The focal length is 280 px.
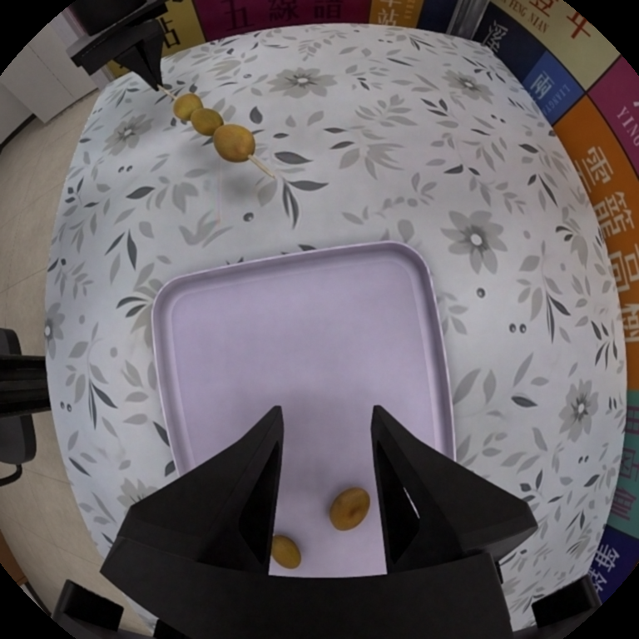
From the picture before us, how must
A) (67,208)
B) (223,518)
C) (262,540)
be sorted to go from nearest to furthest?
1. (223,518)
2. (262,540)
3. (67,208)

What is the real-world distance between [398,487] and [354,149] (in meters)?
0.259

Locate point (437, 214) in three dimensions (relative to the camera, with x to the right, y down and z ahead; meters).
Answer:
(0.103, -0.092, 0.215)

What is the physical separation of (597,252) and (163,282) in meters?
0.484

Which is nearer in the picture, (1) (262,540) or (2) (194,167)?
(1) (262,540)

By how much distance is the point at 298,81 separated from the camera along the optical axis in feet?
0.776

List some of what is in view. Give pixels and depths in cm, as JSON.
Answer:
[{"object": "olive", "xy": [341, 512], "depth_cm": 16.1}]

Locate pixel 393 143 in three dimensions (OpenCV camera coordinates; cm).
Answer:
(7.1, -17.0, 22.4)

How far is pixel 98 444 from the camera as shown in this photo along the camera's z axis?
191 mm

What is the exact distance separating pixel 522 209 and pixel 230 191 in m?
0.289

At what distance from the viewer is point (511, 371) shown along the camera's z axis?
0.199m

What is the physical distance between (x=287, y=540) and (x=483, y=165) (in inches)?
15.46

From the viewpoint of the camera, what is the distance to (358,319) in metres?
0.201

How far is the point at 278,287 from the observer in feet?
0.669

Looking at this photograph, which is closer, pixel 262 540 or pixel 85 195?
pixel 262 540

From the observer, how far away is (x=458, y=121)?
230mm

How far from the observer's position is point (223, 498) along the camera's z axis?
1.84 inches

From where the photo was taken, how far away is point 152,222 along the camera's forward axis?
0.708 ft
